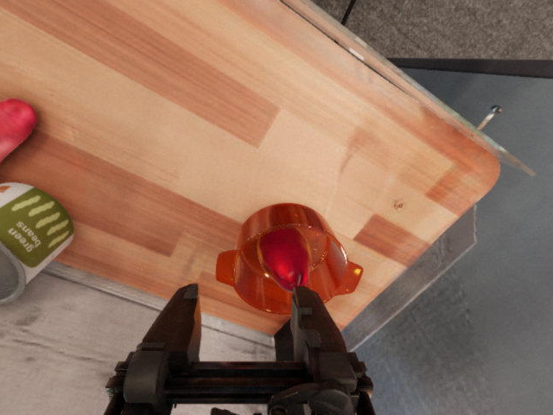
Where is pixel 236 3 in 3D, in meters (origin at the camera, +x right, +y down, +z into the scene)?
(-0.022, -0.110, 0.143)

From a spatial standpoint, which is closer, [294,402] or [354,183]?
[294,402]

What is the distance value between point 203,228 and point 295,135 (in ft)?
0.33

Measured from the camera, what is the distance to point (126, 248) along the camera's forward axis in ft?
0.70

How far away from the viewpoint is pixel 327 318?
11.7 centimetres

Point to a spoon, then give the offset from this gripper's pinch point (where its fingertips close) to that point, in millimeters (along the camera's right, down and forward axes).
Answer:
(13, 118), offset (-139, -104, 7)

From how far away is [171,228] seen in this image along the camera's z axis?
8.15 inches

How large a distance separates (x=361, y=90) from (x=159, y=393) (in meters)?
0.18

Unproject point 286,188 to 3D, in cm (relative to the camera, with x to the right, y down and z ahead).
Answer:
(0.7, -1.4, 19.9)

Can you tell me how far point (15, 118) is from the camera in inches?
5.81

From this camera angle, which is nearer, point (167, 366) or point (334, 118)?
point (167, 366)

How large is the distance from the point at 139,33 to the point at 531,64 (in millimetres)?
390

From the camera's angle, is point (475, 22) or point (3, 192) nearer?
point (3, 192)

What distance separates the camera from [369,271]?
24.7 centimetres

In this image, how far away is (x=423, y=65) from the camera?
47.2cm

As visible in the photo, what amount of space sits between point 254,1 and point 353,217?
0.518ft

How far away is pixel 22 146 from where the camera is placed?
16.6 centimetres

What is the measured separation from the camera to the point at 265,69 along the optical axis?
0.16 m
